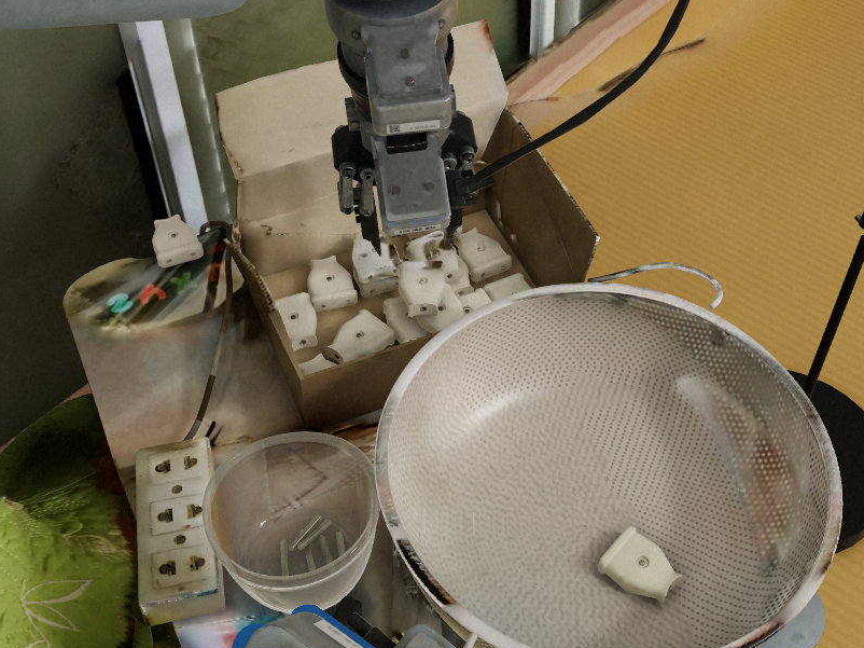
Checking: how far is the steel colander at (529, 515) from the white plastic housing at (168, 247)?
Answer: approx. 37.4 cm
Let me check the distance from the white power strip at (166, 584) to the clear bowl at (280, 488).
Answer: approx. 9.4 cm
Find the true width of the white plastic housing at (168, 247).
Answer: approx. 3.5 cm
